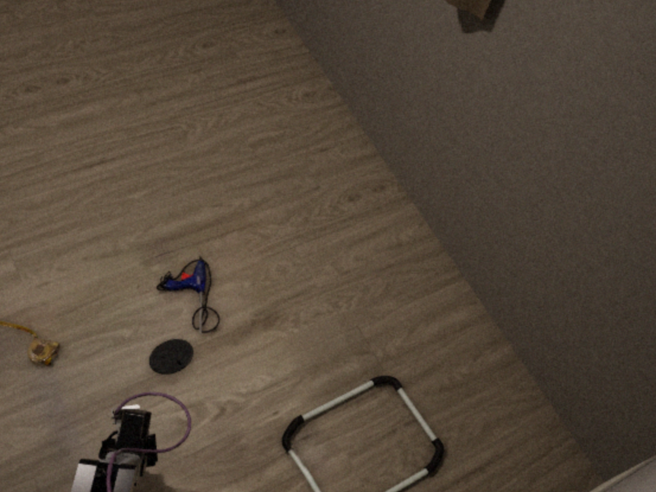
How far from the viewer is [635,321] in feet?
5.590

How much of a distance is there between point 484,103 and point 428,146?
31.8 centimetres

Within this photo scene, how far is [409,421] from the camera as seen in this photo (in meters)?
2.008

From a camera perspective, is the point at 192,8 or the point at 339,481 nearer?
the point at 339,481

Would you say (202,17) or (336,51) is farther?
(202,17)

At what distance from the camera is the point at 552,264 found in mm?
1893

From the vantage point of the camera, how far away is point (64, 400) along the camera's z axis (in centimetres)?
188.1

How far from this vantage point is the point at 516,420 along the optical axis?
2.063 metres

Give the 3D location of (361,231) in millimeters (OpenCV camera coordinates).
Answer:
(102, -44, 2302)

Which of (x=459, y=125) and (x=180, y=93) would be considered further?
(x=180, y=93)

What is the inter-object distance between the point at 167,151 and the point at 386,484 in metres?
1.188

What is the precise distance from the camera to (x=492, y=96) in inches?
73.75

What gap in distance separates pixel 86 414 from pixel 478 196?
1178 millimetres

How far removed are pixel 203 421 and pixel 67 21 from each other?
147.2 centimetres

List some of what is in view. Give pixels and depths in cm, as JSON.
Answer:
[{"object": "blue glue gun", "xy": [198, 276], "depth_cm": 209.2}, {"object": "beige tape measure", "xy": [44, 356], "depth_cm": 190.0}]

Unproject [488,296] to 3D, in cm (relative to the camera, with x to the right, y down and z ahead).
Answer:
(47.0, 15.0, 219.9)

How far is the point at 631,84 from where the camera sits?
1489mm

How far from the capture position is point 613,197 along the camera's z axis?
1632 mm
